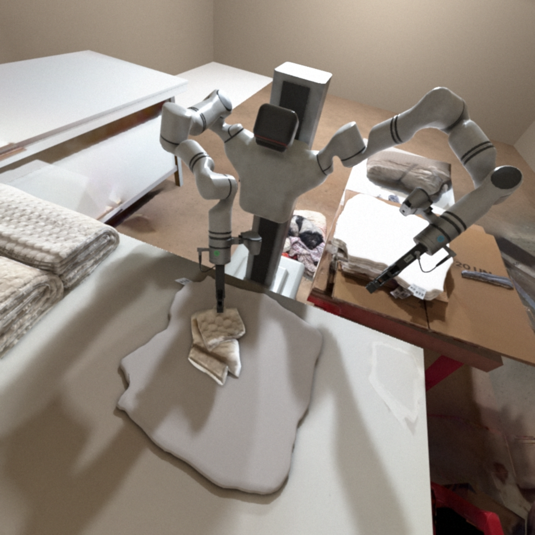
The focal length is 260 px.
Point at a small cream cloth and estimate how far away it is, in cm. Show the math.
Location: (216, 328)
Endpoints: (214, 379), (218, 313)
Apparent size = sqrt((218 - 214)^2 + (379 - 313)^2) = 66 px
Real size: about 17.1 cm
Depth = focal length * real size / apparent size = 260 * 17.1 / 66 = 67.4 cm
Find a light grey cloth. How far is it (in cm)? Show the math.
Location: (218, 432)
Endpoints: (178, 457), (279, 304)
Apparent size = sqrt((279 - 178)^2 + (457 - 304)^2) = 183 px
Real size: about 45.3 cm
Depth = focal length * real size / apparent size = 260 * 45.3 / 183 = 64.4 cm
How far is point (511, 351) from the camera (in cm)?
87.2
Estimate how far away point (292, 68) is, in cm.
87.2
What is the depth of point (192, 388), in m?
0.64
